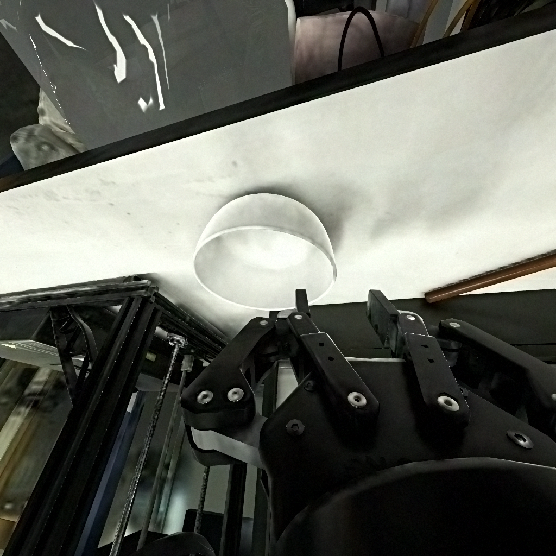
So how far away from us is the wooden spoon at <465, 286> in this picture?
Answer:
roughly 25.6 cm
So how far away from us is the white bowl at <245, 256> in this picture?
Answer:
roughly 23.9 cm
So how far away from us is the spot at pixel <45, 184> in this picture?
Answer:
roughly 18.3 cm
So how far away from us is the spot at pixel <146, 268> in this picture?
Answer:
roughly 27.4 cm
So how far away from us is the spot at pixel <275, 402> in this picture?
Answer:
roughly 26.9 cm
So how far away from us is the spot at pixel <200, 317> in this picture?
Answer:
roughly 38.5 cm
